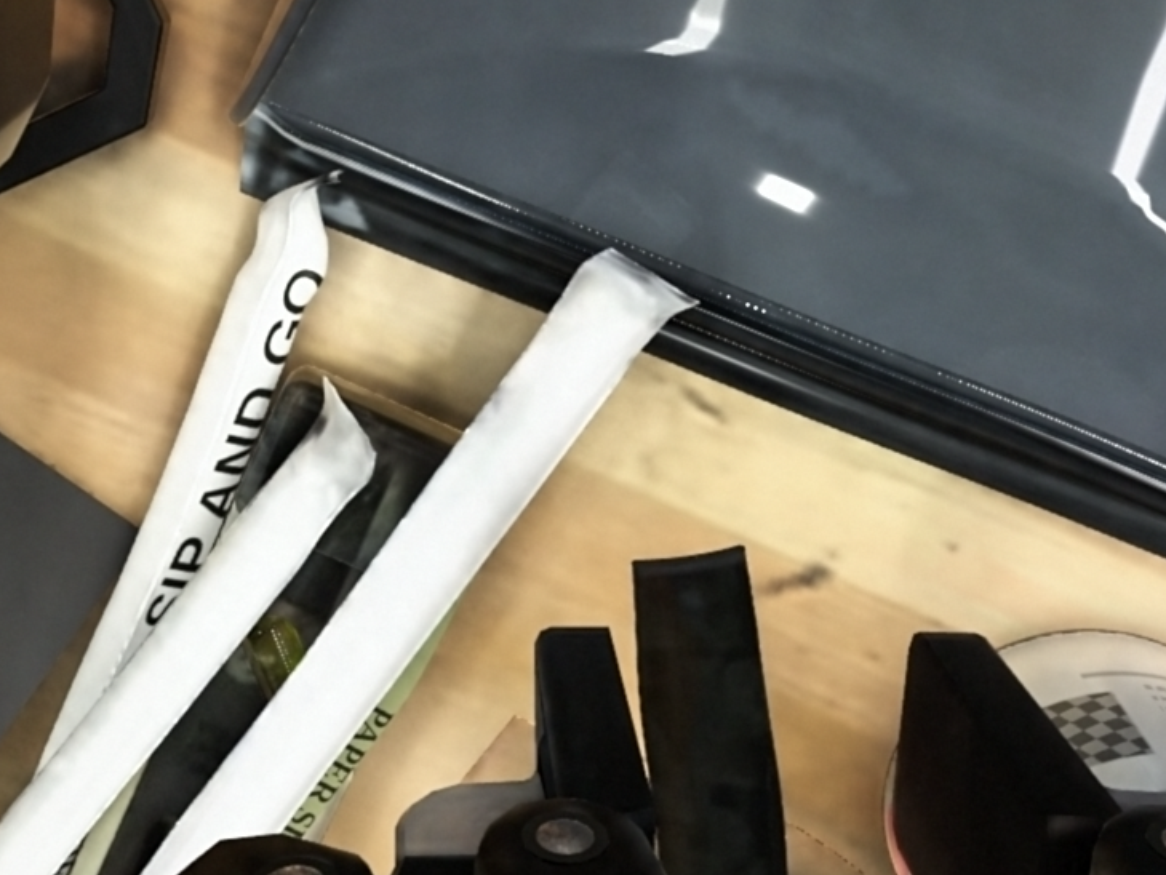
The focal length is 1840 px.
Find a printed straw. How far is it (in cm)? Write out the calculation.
Pixel: (287, 248)
Opposite edges: (166, 466), (233, 493)
Apparent size = √((233 - 166)² + (493 - 466)²) = 72 px
Real size ≈ 1.3 cm
Depth = focal length × real size / apparent size = 1840 × 1.3 / 72 = 33.2 cm
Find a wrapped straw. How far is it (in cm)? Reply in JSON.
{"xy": [327, 455], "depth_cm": 32.0}
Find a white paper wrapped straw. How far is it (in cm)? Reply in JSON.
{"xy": [338, 727], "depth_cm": 33.9}
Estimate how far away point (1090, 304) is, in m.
0.329
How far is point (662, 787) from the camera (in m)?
0.292
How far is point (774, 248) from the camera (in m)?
0.330
